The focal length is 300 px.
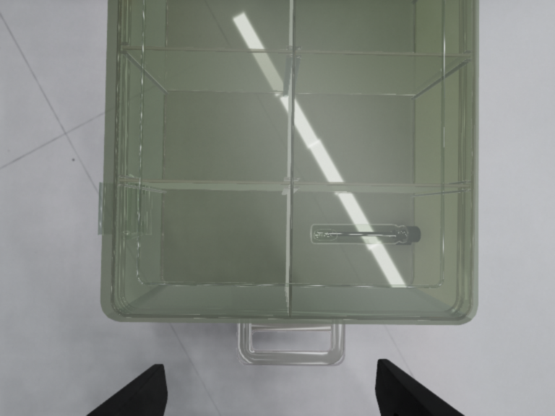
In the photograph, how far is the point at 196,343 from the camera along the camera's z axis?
0.15 meters

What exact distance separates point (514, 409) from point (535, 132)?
0.14m

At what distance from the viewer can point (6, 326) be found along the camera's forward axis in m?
0.15

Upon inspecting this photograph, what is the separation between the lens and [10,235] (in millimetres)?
147

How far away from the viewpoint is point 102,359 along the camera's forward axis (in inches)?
5.77

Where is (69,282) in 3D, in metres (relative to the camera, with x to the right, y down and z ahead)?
(-0.101, 0.036, 0.147)

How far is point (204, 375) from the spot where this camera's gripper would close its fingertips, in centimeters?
6.4

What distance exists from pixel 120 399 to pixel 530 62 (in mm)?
220

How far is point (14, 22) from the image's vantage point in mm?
149

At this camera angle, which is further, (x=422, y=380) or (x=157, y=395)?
(x=422, y=380)

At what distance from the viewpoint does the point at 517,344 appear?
150 millimetres

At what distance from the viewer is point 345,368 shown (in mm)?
148

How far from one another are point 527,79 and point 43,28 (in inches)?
9.58

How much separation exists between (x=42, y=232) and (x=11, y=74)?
7.9cm

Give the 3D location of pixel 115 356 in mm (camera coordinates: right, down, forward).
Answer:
(-79, 72, 147)

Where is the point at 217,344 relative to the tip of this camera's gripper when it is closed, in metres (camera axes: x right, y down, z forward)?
(-0.027, 0.011, 0.048)

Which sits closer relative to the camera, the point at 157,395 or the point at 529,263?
the point at 157,395

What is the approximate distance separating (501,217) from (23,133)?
0.788 ft

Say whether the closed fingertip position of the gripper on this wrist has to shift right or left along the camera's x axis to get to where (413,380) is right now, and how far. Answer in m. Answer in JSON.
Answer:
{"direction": "right", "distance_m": 0.039}

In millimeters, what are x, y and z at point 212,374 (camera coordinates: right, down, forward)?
(-32, 81, 147)

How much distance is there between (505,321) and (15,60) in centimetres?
27.5

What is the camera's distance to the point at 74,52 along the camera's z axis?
0.489 ft

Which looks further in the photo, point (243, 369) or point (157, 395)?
point (243, 369)

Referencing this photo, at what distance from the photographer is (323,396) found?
148 mm

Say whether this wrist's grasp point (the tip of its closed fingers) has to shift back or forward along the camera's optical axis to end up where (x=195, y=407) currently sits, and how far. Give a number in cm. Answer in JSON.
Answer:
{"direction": "forward", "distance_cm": 4.7}
